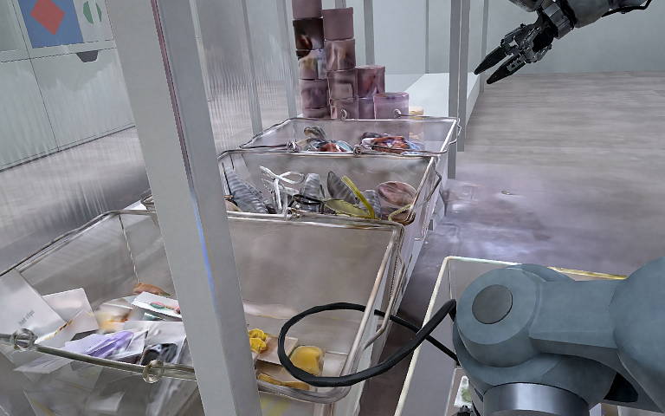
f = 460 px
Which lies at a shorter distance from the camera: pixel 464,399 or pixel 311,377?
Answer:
Should be pixel 311,377.
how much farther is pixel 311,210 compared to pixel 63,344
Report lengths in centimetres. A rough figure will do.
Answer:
I'd say 22cm.
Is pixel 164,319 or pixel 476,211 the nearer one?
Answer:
It's pixel 164,319.
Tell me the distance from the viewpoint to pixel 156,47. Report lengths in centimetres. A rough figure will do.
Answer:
The camera is 19cm from pixel 156,47.
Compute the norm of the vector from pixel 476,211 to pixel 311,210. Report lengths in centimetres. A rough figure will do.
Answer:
63cm or so.
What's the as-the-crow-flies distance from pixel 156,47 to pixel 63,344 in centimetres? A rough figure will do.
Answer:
They're about 40cm apart.
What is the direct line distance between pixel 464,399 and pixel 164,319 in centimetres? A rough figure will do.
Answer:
It's about 40cm.
